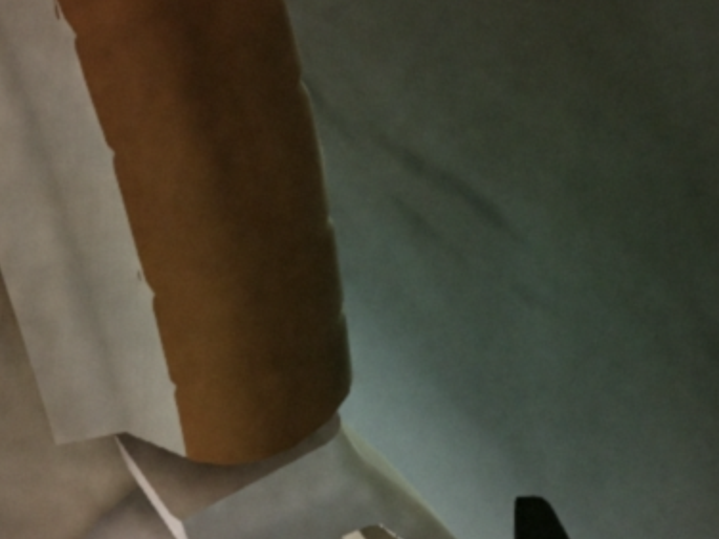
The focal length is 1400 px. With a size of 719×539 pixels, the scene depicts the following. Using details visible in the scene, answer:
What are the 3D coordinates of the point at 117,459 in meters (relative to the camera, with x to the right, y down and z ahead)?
(-0.016, 0.012, 0.093)

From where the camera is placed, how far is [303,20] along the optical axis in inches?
9.66

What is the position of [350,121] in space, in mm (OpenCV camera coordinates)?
(-1, -27, 252)

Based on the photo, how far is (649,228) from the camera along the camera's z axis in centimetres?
17.0

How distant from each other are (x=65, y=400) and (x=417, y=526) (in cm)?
2.7

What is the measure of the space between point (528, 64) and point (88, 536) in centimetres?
9.9

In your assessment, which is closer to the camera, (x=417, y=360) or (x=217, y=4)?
(x=217, y=4)

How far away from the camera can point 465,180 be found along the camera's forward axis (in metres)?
0.22

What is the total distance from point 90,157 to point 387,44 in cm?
14.2

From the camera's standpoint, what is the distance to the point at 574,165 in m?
0.18

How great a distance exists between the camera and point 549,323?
218 mm

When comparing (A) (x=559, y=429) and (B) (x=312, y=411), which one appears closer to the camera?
(B) (x=312, y=411)

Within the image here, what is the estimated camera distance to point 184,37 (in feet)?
0.24

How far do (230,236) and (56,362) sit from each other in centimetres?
1.5

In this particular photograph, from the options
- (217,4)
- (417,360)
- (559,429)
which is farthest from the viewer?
(417,360)

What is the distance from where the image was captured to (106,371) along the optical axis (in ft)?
0.29

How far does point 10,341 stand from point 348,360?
2.1 centimetres

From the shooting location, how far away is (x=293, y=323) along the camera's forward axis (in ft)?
0.28

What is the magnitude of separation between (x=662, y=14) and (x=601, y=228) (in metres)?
0.05

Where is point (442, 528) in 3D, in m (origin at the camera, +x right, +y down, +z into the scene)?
(0.006, 0.019, 0.103)

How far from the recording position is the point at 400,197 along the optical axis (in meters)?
0.25

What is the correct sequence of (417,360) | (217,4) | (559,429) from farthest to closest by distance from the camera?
(417,360) > (559,429) > (217,4)
